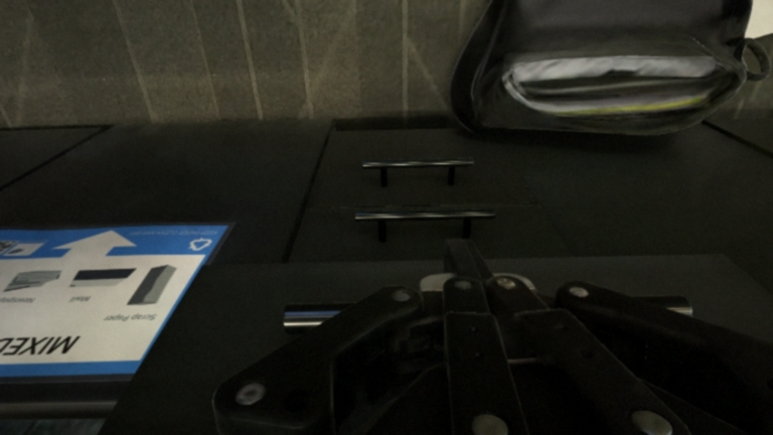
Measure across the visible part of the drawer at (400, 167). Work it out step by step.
Actual span ≈ 30.3 cm
Endpoints: (318, 169), (513, 165)
Span in the image = √((513 − 318)² + (169 − 165)²) = 195 px
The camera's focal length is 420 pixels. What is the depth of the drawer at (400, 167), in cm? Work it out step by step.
Depth = focal length × actual span ÷ span in the image = 420 × 30.3 ÷ 195 = 65.3 cm
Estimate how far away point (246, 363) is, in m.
0.18
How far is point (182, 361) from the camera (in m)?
0.19
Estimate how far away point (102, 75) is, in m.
0.85
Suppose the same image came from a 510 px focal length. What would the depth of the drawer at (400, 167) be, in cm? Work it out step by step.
Depth = focal length × actual span ÷ span in the image = 510 × 30.3 ÷ 195 = 79.2 cm
